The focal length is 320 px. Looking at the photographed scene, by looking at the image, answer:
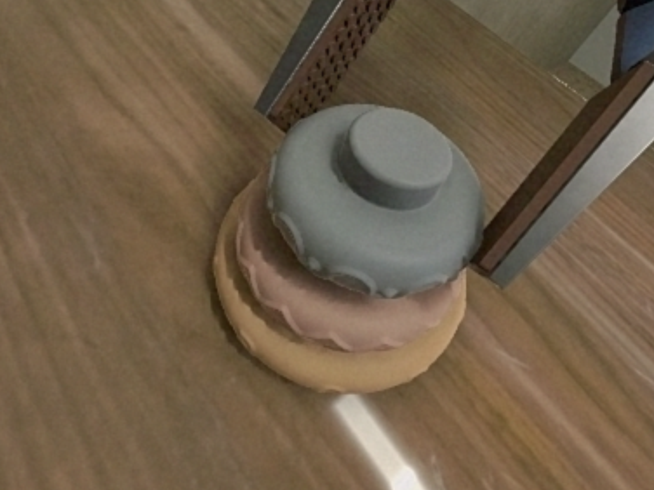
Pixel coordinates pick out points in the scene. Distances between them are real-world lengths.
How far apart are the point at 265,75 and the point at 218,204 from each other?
0.294 ft

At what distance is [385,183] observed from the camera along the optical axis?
68mm

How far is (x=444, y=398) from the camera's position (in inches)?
4.48

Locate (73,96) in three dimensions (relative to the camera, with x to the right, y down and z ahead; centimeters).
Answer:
(-11.3, -6.8, 14.5)

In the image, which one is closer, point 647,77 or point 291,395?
point 647,77

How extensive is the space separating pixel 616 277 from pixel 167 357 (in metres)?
0.20

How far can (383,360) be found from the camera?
3.87 inches

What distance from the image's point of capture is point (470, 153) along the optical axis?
0.18m

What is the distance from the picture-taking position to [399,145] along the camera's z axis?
0.07m

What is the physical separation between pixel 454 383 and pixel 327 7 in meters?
0.12

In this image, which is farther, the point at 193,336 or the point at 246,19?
the point at 246,19

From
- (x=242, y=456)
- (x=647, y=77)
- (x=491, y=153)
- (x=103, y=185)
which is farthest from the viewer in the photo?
(x=491, y=153)

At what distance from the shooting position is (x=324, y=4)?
0.248ft

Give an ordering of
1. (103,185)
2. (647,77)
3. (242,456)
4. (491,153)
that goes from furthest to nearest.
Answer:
(491,153) > (103,185) > (242,456) > (647,77)

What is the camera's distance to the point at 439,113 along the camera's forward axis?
19.0 centimetres

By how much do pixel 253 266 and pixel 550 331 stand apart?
0.12m

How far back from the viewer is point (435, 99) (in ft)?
0.64

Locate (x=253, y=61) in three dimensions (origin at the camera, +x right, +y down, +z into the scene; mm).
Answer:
(-41, -106, 180)

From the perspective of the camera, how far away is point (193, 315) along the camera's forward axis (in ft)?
0.37

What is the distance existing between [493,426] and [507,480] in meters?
0.01

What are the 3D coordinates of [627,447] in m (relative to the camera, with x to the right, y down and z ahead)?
(0.108, 0.072, 0.117)

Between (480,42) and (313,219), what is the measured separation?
0.863 feet
